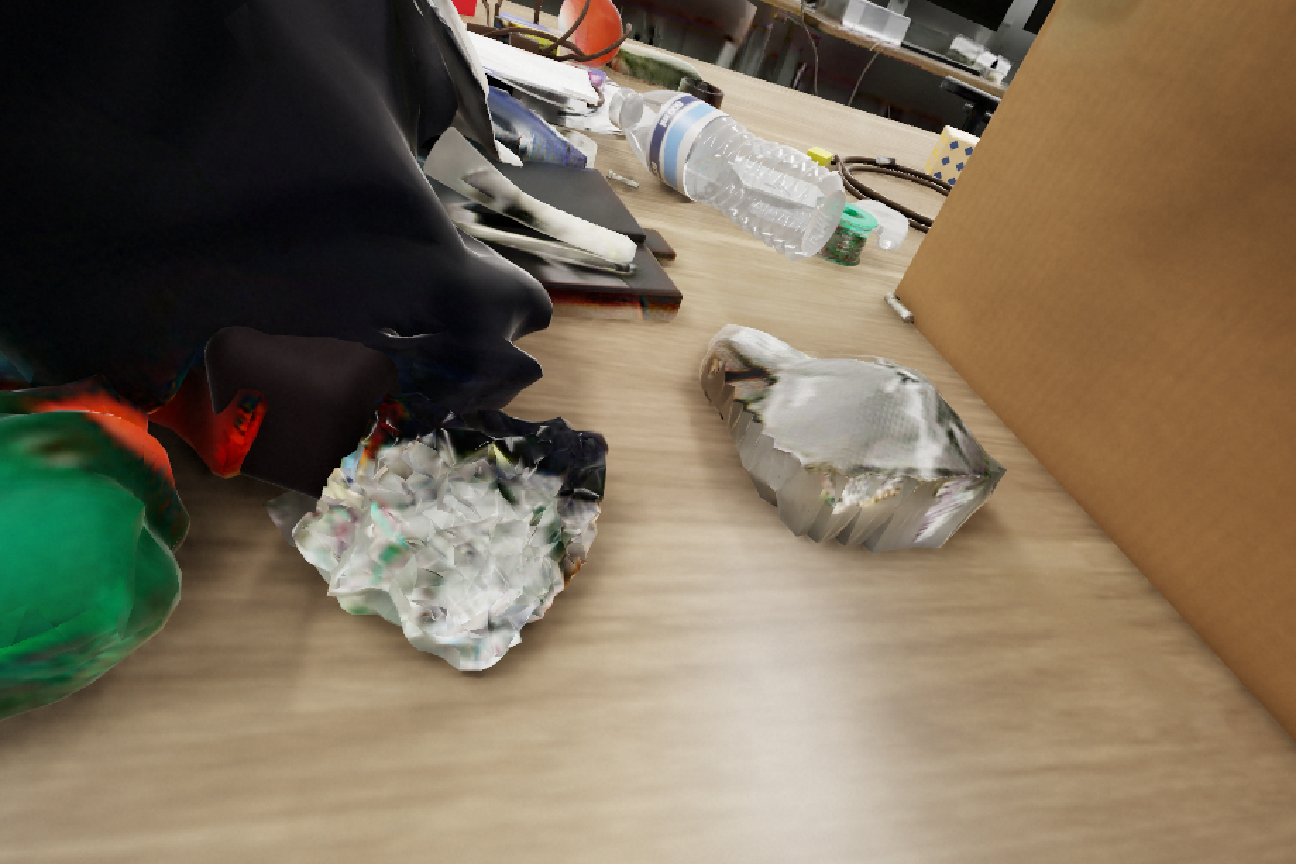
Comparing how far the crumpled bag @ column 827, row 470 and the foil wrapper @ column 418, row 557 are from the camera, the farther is the crumpled bag.
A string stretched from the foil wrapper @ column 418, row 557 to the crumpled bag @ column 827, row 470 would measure 134 mm.
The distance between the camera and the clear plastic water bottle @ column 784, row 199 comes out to 411 mm.
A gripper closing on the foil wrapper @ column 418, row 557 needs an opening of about 79 mm.
